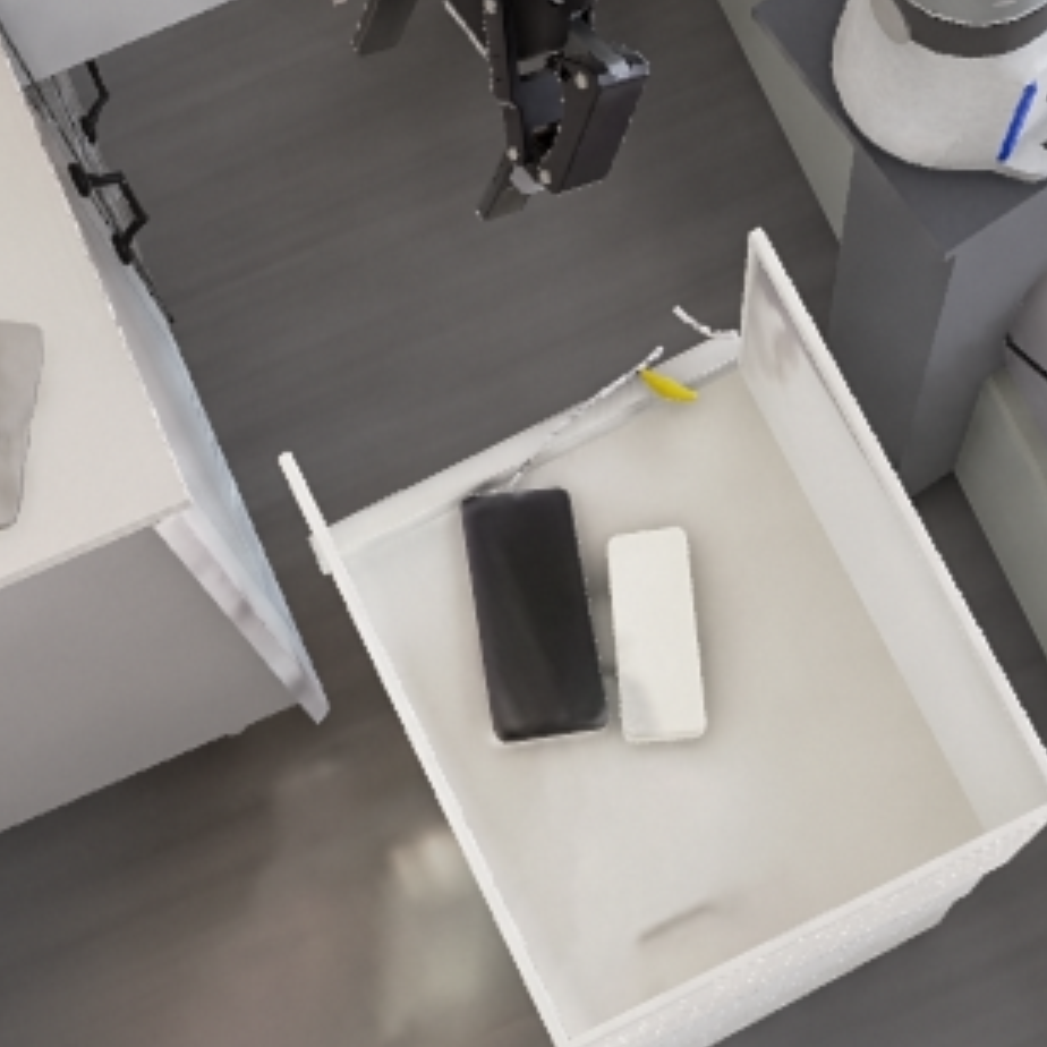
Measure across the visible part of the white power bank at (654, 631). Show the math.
Physical size ≈ 14.7 cm
Endpoints: (644, 530), (665, 740)
Apparent size = √((665 − 644)² + (740 − 530)²) = 211 px
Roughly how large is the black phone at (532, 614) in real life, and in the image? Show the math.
Physical size ≈ 17.6 cm
Endpoints: (512, 493), (553, 737)
Apparent size = √((553 − 512)² + (737 − 493)²) = 247 px
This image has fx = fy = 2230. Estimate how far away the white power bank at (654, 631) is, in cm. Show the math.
Distance from the camera = focal length × physical size / apparent size = 2230 × 14.7 / 211 = 155.4 cm
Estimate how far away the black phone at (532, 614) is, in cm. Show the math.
Distance from the camera = focal length × physical size / apparent size = 2230 × 17.6 / 247 = 158.9 cm
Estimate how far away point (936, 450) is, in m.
1.940
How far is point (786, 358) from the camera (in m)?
1.434
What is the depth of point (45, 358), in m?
1.352
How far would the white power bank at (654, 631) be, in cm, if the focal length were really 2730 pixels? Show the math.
Distance from the camera = focal length × physical size / apparent size = 2730 × 14.7 / 211 = 190.2 cm
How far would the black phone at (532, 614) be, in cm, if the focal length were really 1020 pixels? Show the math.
Distance from the camera = focal length × physical size / apparent size = 1020 × 17.6 / 247 = 72.7 cm
